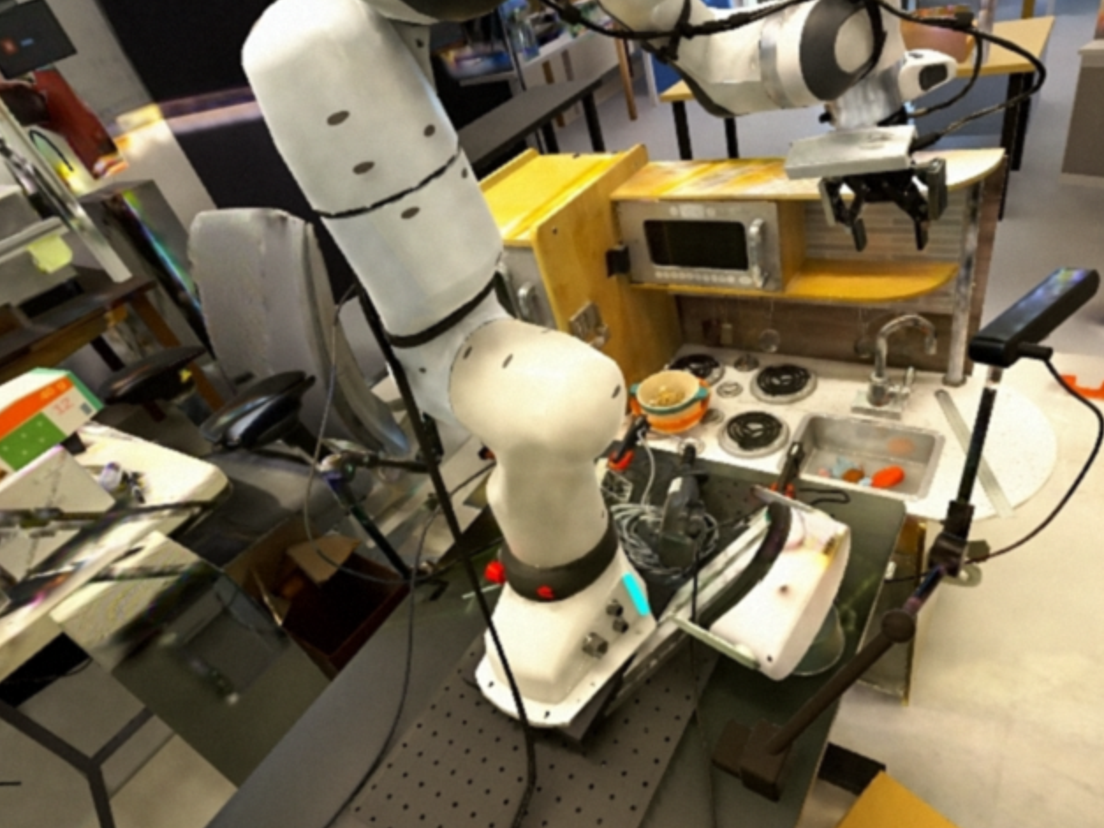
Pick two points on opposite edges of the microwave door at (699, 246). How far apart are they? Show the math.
Actual span ≈ 16.5 cm
Opposite edges: (699, 199), (699, 287)
Span in the image = 287 - 199 = 88 px
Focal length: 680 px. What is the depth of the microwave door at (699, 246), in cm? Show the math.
Distance from the camera = focal length · actual span / span in the image = 680 · 16.5 / 88 = 127.5 cm
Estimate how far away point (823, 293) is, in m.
1.156
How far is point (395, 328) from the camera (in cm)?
52.0
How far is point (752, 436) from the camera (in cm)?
127.8
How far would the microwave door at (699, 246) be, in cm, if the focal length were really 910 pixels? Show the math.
Distance from the camera = focal length · actual span / span in the image = 910 · 16.5 / 88 = 170.6 cm
